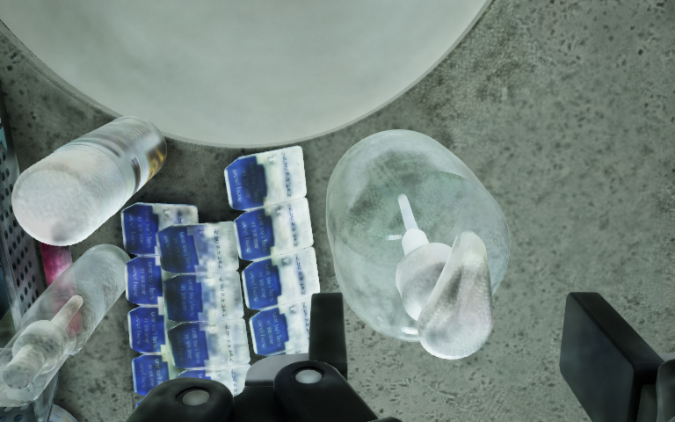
Work out how far the small white bottle at x=137, y=156 is from the small clear bottle at x=98, y=290. Use a full sentence.
Answer:
A straight line from the small white bottle at x=137, y=156 to the small clear bottle at x=98, y=290 would be 7.1 cm long.
I need to know which of the small white bottle at x=137, y=156 and pixel x=148, y=81 is farther from the camera. Use a full sentence.
Answer:
Of the two, the small white bottle at x=137, y=156 and pixel x=148, y=81, the farther is pixel x=148, y=81.
Give me the range from the camera to the small clear bottle at x=98, y=290. Use a full sentence.
Answer:
Along the camera's viewing axis, the small clear bottle at x=98, y=290 is 34.4 cm out.
Estimate, in the real 3D scene, the distance from pixel x=627, y=396 to pixel x=559, y=399. Use a full sentence.
Answer:
A string stretched from pixel x=627, y=396 to pixel x=559, y=399 would measure 32.2 cm.
What distance is pixel x=606, y=341 from the camera at? Use a full sentence.
Answer:
The distance between the lens and pixel x=606, y=341 is 14.2 cm.
distance pixel x=506, y=367 and pixel x=366, y=356
Use a full sentence.
Answer:
The real-world distance between pixel x=506, y=367 and pixel x=366, y=356 is approximately 8.6 cm.
